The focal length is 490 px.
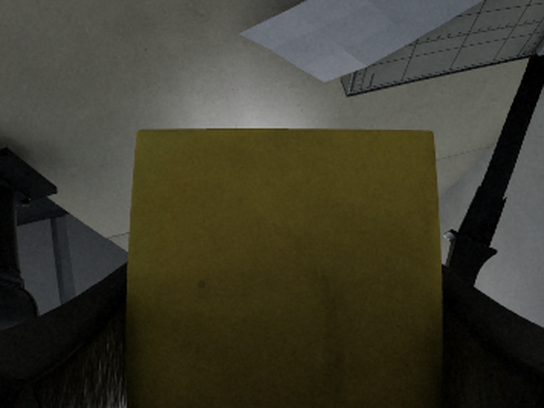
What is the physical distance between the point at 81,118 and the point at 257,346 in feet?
1.278

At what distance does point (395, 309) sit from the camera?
8.8cm

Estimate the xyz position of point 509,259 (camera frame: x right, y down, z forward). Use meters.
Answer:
(0.487, 0.118, 0.931)

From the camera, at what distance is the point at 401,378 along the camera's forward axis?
86mm

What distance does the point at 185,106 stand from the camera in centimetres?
45.2

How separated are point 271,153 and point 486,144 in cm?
82.6

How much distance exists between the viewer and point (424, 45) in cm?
37.6

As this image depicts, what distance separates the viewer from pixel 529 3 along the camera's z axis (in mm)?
344

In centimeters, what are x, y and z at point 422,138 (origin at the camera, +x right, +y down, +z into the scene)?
(3.0, -1.3, 9.3)

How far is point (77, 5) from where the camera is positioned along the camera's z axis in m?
0.286

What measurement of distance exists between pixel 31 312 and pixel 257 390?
432 millimetres

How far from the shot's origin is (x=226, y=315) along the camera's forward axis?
0.291 ft

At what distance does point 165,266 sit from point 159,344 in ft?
0.048

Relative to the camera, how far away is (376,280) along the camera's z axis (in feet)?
0.292
